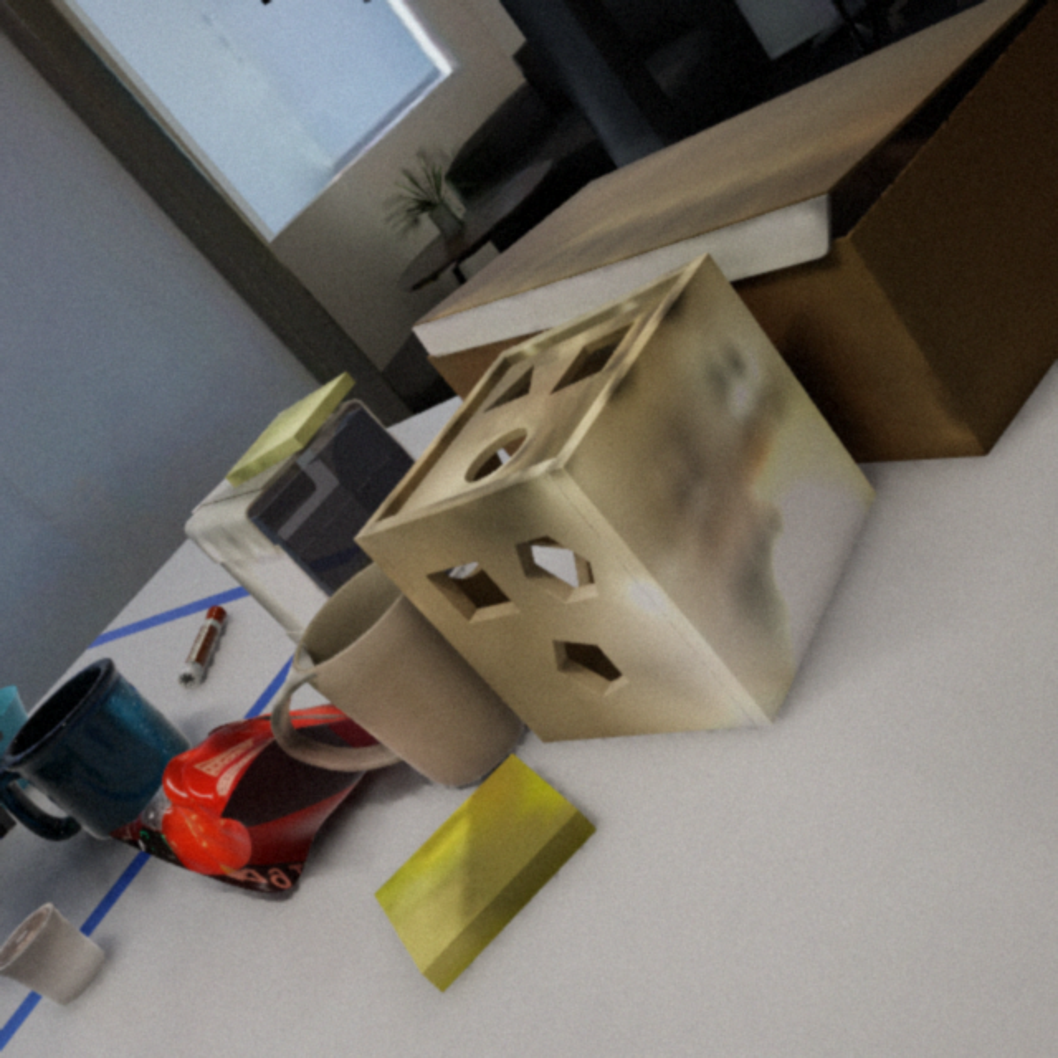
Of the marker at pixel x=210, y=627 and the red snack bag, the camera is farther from the marker.
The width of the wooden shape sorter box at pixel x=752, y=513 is 7.7 inches.
